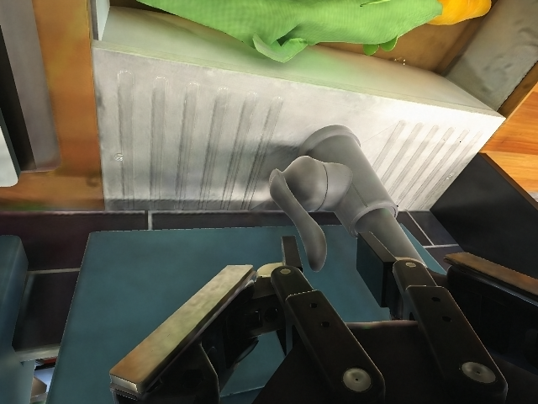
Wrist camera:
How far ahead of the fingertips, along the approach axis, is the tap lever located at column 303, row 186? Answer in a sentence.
Looking down the gripper's axis, the fingertips are behind the tap lever located at column 303, row 186 by 31 mm.
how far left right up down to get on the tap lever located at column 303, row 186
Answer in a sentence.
Lining the jaws up with the tap lever located at column 303, row 186 requires a translation of 9 mm to the left and 27 mm up.
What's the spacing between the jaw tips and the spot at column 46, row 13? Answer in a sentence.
Measured from the fingertips, the spot at column 46, row 13 is 174 mm away.
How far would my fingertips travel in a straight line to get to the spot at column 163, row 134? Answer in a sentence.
The distance separating the spot at column 163, row 134 from the fingertips is 124 mm.
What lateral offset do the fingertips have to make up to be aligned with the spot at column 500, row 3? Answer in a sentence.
In the left-right direction, the spot at column 500, row 3 is displaced from the claw by 182 mm to the right.
